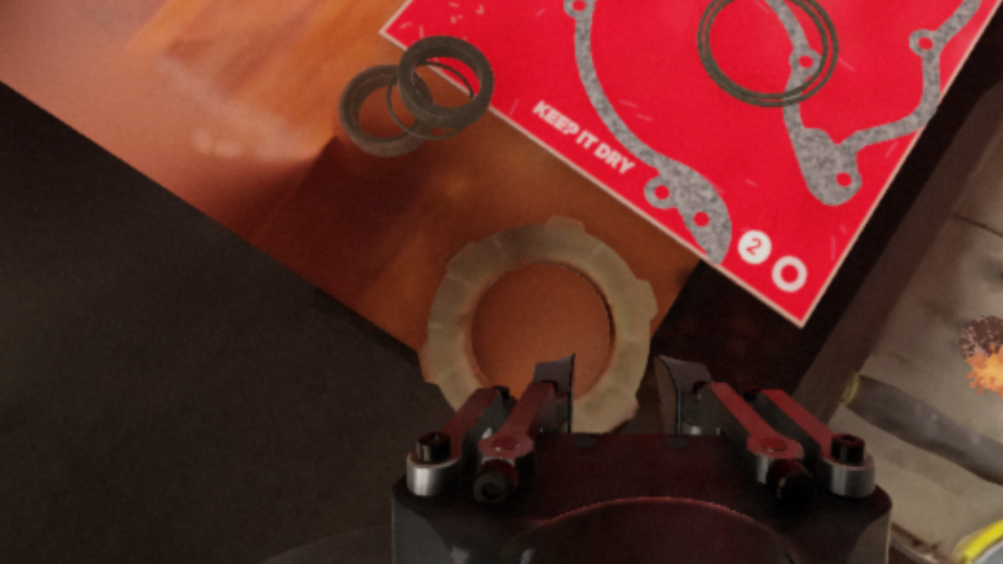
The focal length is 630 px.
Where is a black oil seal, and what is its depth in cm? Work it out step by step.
Pixel: (467, 50)
Opposite edges: (397, 82), (494, 82)
Size in the image = 494 - 397 = 97 px
True size ≈ 4.0 cm
Distance from the camera = focal length × true size / size in the image = 630 × 4.0 / 97 = 26.0 cm
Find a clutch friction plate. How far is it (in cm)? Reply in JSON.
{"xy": [627, 304], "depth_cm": 26.3}
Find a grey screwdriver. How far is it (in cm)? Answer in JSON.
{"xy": [914, 427], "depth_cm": 31.6}
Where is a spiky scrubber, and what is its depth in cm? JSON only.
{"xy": [979, 348], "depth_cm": 33.8}
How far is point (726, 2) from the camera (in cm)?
29.8
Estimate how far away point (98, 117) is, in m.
0.284
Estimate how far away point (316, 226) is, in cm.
27.3
